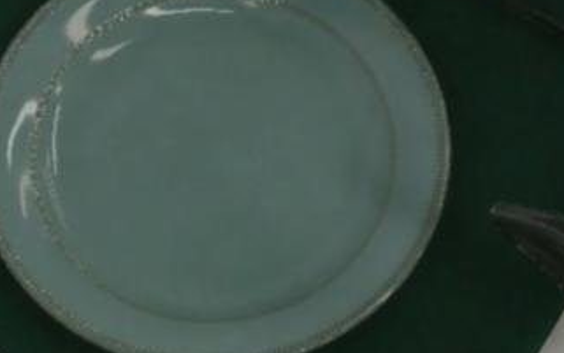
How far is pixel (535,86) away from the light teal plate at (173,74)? 0.17 metres
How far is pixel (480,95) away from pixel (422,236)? 0.09 metres
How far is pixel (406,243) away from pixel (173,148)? 0.12 metres
